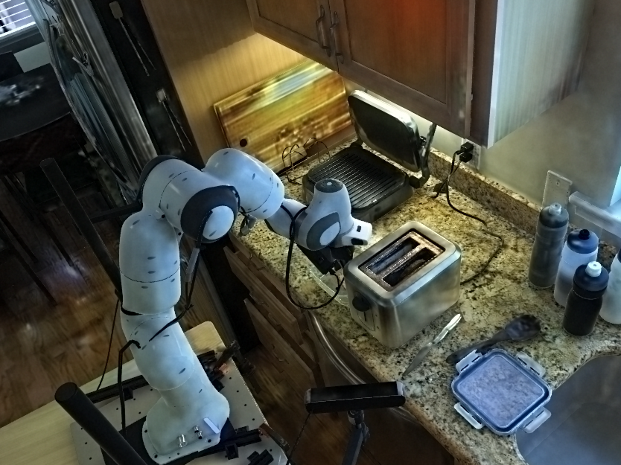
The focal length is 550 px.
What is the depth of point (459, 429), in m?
1.230
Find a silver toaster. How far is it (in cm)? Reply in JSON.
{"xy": [397, 305], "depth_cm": 126.7}
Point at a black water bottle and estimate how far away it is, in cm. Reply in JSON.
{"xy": [588, 300], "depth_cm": 124.0}
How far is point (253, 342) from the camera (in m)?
2.570
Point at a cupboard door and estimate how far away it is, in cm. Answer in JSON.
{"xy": [396, 24], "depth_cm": 114.5}
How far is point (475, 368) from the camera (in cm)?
131.9
